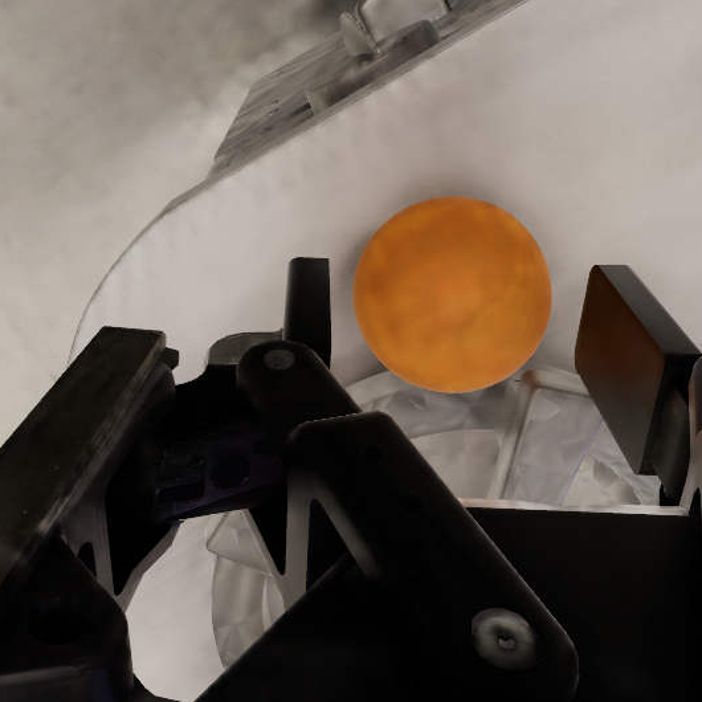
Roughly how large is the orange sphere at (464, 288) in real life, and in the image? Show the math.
True span ≈ 3.9 cm
Edge pixels: (364, 339), (541, 250)
Span in the image = sqrt((541 - 364)^2 + (339 - 250)^2) = 198 px
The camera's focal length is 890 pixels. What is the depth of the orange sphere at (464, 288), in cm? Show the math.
Depth = focal length * true span / span in the image = 890 * 3.9 / 198 = 17.5 cm
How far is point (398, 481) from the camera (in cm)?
9.4
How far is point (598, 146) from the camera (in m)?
0.197
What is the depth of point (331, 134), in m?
0.198
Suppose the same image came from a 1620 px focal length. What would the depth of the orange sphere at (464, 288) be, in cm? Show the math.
Depth = focal length * true span / span in the image = 1620 * 3.9 / 198 = 31.9 cm
